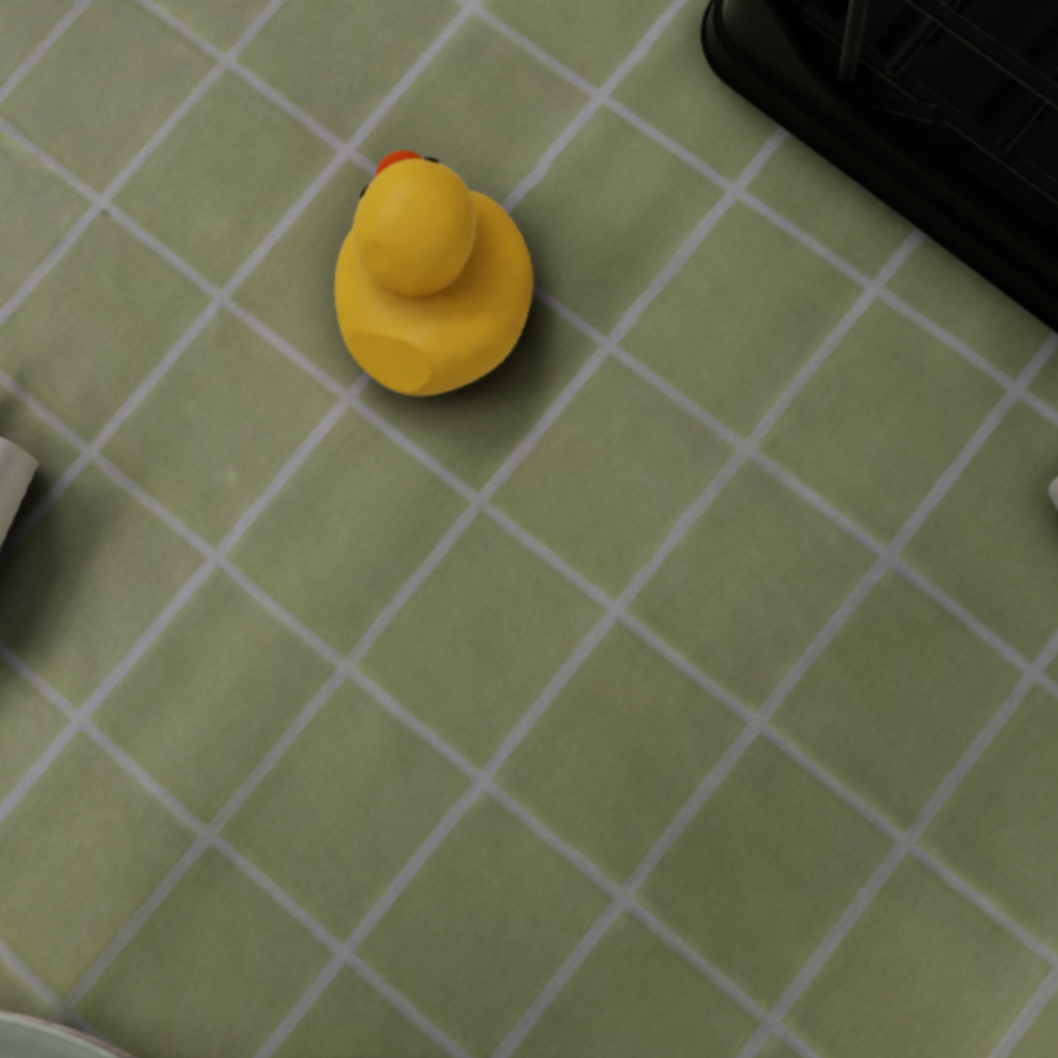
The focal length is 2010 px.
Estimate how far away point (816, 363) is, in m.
0.46
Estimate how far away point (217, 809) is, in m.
0.44
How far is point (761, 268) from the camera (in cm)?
46.8
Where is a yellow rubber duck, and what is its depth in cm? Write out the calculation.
Position in the image: (455, 271)
Endpoints: (395, 391), (467, 188)
Size in the image = sqrt((467 - 395)^2 + (391 - 188)^2) = 215 px
Real size ≈ 5.0 cm
Distance = focal length * real size / size in the image = 2010 * 5.0 / 215 = 46.7 cm
